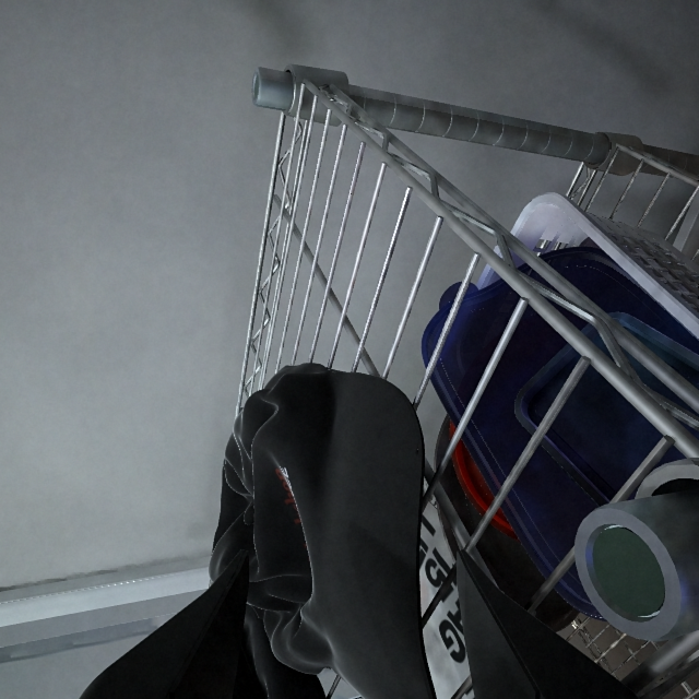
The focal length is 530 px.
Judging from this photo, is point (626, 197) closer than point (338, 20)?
No

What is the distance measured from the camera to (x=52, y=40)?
0.583 metres

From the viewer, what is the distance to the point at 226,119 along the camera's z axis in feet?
2.234

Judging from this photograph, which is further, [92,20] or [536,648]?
[92,20]

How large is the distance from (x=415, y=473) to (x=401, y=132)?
67.5cm

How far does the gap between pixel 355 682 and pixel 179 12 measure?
68.1 cm

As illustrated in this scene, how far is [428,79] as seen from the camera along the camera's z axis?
74.7cm

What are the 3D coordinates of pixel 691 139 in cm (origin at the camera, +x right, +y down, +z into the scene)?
(62.0, -38.0, 96.4)

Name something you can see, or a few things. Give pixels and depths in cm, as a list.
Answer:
- dark cap [295,462]: 26.4 cm
- white basket [556,223]: 45.0 cm

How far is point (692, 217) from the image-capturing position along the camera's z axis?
1.037m

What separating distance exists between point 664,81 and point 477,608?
1.017 meters

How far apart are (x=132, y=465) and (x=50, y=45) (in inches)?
23.61

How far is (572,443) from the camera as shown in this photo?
1.221 feet

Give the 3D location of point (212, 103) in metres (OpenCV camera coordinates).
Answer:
(-0.171, -0.308, 0.666)

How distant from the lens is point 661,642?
1.207 metres

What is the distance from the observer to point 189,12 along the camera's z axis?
0.614 m

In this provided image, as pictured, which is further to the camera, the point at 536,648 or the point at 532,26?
the point at 532,26

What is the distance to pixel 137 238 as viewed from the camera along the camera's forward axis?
71.0cm
